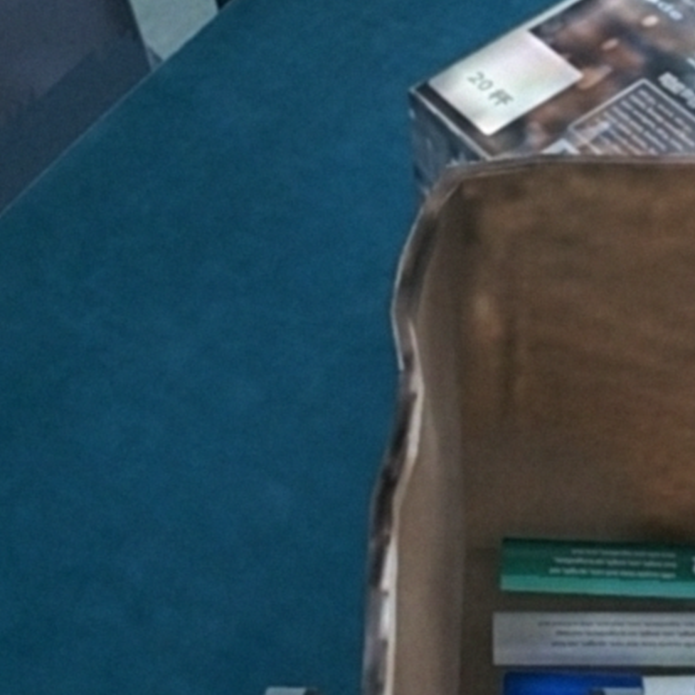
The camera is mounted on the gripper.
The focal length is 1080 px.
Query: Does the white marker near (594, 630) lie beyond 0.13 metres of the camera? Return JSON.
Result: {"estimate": true}
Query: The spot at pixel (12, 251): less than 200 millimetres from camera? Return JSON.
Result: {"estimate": false}
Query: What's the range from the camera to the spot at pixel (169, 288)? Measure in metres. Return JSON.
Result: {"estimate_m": 0.390}
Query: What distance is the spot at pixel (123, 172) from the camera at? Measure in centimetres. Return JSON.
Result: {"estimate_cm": 42.4}
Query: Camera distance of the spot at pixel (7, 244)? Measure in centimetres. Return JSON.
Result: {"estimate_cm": 40.9}
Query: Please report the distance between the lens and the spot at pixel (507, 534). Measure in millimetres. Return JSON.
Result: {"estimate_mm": 309}
